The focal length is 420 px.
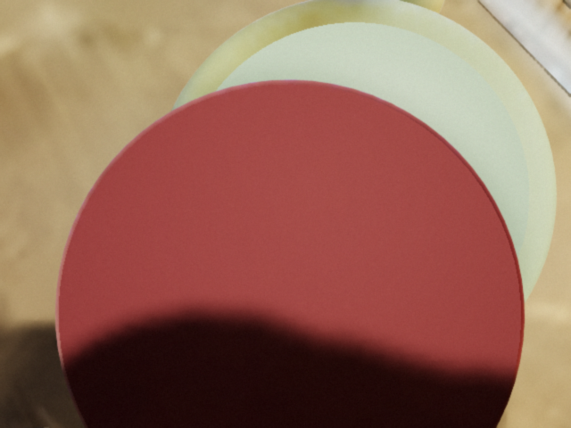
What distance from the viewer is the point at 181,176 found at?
79 millimetres

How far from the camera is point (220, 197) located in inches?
3.09

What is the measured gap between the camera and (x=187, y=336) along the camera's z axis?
7.9cm

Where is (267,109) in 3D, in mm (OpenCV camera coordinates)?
(-3, -20, 78)

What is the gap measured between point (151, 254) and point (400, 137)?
52 mm

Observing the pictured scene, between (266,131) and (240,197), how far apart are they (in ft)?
0.04

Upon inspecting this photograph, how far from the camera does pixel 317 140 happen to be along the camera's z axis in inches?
3.07

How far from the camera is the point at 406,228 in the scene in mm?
78

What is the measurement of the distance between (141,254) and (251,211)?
0.02 metres

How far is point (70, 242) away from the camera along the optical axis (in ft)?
0.26

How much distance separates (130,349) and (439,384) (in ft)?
0.19

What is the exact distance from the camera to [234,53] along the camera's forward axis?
99mm

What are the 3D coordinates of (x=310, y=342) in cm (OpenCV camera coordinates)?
(0.5, 2.4, 7.8)

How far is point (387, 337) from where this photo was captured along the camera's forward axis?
0.08m

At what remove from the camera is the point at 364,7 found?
98 mm

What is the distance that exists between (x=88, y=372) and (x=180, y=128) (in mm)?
50

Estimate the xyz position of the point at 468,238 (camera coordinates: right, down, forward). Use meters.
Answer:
(0.034, 0.005, 0.077)

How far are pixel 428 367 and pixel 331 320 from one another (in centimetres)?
2.0
